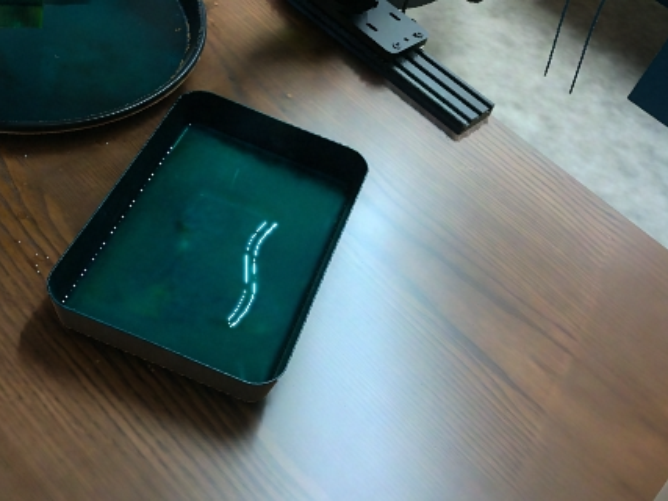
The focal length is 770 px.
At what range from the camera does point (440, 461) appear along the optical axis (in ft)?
1.912

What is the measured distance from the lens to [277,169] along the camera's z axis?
2.348 feet

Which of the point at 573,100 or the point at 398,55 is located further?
the point at 573,100

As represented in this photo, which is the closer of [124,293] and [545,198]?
[124,293]

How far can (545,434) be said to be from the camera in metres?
0.620

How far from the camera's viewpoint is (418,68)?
85.9 cm

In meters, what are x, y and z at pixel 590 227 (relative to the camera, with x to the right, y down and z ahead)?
(0.258, -0.023, 0.784)

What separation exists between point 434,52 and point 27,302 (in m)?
1.807

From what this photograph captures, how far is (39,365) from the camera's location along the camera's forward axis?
552 mm

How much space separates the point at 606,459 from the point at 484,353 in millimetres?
125

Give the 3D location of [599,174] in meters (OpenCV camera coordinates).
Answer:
(0.695, -0.199, 2.036)

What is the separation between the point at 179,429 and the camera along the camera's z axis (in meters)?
0.548

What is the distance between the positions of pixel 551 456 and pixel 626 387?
0.110 metres

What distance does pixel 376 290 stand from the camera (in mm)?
669

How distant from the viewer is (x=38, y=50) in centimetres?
74.9

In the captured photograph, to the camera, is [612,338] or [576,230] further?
[576,230]

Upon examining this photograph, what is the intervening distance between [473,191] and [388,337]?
0.210 m
